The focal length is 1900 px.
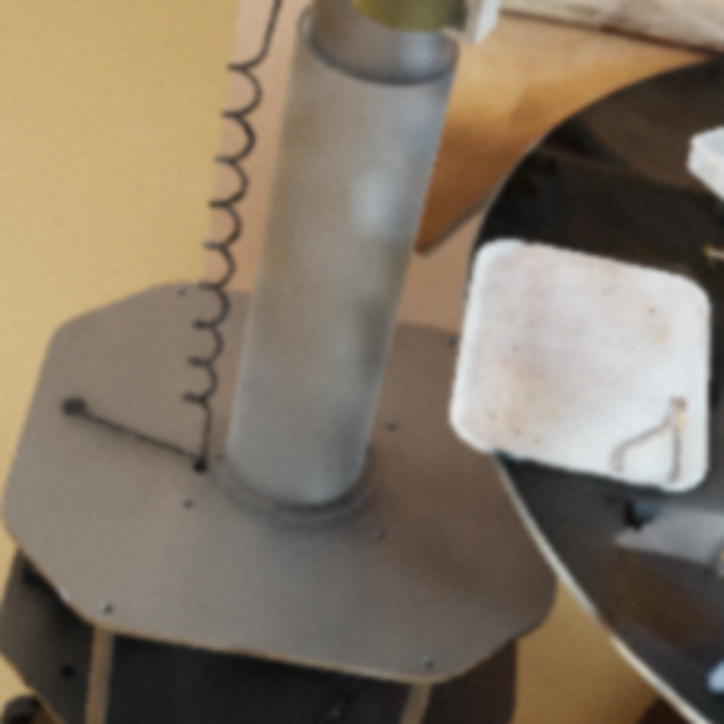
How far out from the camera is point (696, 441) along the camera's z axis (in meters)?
1.728

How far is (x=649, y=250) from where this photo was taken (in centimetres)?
193.9

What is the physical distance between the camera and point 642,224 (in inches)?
77.57

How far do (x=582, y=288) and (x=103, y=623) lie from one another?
60.6cm

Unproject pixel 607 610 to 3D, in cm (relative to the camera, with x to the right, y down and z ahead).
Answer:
(20.3, 20.6, 155.7)

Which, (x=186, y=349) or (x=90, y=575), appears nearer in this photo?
(x=90, y=575)

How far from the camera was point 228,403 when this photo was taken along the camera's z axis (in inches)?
88.75

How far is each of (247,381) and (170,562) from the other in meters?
0.214

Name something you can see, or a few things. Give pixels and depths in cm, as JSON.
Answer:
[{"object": "white perforated tray", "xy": [546, 317], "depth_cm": 182.5}]

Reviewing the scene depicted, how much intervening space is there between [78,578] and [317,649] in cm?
26.5

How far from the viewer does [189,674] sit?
2.208 m

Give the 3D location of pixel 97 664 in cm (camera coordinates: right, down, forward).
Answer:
(-28.6, 32.7, 203.9)

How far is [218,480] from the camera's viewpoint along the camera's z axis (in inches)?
84.93

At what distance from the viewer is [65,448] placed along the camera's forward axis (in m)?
2.155

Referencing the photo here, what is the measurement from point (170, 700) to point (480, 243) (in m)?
0.669

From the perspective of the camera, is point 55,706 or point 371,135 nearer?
point 371,135

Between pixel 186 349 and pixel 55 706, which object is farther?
pixel 186 349

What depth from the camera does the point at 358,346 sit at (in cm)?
198.7
